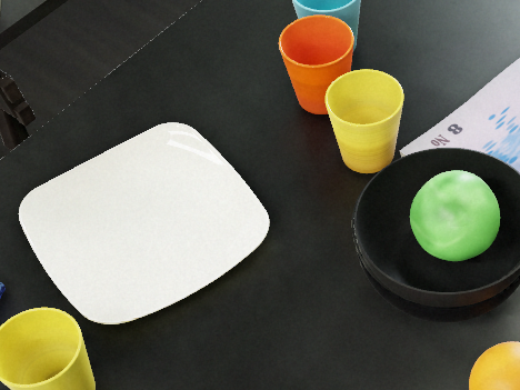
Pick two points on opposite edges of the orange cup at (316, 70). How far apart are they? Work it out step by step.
Physical span ≈ 10.2 cm
Edge pixels: (316, 15), (316, 114)
Span in pixels = 114 - 15 = 99 px
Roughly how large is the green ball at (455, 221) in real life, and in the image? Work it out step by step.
Physical span ≈ 7.9 cm
Edge pixels: (455, 171), (455, 261)
Span in pixels = 261 - 171 = 90 px
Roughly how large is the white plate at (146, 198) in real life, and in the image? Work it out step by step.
Physical span ≈ 21.1 cm
Edge pixels: (49, 274), (239, 175)
Span in pixels = √((239 - 49)² + (274 - 175)²) = 214 px
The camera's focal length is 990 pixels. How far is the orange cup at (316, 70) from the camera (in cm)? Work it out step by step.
Distance = focal length · physical span / span in pixels = 990 · 10.2 / 99 = 102.0 cm
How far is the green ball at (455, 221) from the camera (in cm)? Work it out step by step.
Distance = focal length · physical span / span in pixels = 990 · 7.9 / 90 = 86.9 cm
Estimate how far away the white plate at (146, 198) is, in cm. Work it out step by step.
Distance = focal length · physical span / span in pixels = 990 · 21.1 / 214 = 97.6 cm
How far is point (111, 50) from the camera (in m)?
2.204
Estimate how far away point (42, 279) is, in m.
0.964
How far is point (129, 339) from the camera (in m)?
0.924
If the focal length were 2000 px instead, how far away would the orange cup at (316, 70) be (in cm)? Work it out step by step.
Distance = focal length · physical span / span in pixels = 2000 · 10.2 / 99 = 206.1 cm
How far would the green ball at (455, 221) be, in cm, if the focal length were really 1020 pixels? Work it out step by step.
Distance = focal length · physical span / span in pixels = 1020 · 7.9 / 90 = 89.5 cm
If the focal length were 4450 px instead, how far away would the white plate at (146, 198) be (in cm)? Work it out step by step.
Distance = focal length · physical span / span in pixels = 4450 · 21.1 / 214 = 438.8 cm
